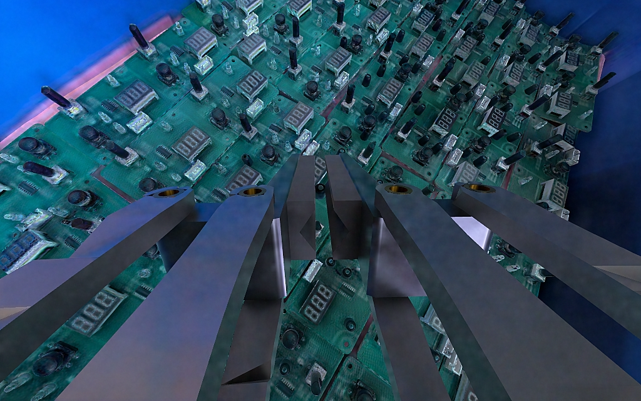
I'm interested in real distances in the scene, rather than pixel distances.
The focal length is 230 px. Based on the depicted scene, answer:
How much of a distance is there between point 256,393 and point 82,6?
24.7cm

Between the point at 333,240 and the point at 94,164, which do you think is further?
the point at 94,164

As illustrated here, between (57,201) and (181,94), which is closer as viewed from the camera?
(57,201)

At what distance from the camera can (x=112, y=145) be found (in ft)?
0.451

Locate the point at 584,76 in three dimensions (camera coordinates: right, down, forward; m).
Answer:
(0.287, -0.134, 0.245)

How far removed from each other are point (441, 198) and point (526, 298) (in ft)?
0.589

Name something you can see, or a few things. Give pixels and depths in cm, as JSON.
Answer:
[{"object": "circuit panel", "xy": [169, 146], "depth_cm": 16.9}]

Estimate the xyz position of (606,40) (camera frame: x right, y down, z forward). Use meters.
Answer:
(0.305, -0.171, 0.241)

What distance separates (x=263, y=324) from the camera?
5.0cm

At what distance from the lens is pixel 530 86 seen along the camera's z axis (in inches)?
9.02

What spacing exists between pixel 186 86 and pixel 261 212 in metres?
0.202

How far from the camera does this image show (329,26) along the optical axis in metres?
0.226

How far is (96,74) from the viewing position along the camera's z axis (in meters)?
0.178

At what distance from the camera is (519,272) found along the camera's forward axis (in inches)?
7.00

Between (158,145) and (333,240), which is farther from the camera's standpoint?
(158,145)

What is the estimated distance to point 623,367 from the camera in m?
0.118

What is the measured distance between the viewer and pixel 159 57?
18.7 cm

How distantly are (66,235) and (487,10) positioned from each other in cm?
43.1
